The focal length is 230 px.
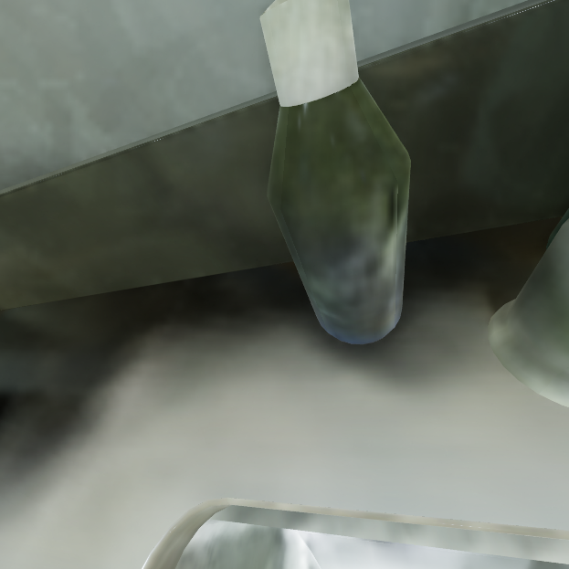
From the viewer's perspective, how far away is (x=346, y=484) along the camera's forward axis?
0.09m

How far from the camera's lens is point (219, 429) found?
0.396 feet

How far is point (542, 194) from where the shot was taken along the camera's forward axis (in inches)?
4.59

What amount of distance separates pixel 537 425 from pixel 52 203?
10.95 inches

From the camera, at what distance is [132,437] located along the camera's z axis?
13.4 centimetres

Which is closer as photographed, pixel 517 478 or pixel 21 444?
pixel 517 478

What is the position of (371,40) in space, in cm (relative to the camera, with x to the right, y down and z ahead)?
(4.0, -11.2, 9.1)

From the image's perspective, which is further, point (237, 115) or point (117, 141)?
point (117, 141)

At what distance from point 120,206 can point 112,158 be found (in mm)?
34

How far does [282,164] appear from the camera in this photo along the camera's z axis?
62 mm

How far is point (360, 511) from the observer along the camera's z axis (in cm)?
8.7

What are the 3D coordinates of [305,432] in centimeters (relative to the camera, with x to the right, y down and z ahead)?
(1.0, 6.3, 10.7)

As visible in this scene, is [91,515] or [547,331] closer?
[547,331]

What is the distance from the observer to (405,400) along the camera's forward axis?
10.1cm

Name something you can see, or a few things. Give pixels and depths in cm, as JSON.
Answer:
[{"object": "hand soap", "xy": [349, 272], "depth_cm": 7.7}]

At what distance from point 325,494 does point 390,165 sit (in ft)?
0.38

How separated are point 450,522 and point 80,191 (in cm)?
23.8

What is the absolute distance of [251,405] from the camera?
12.2cm
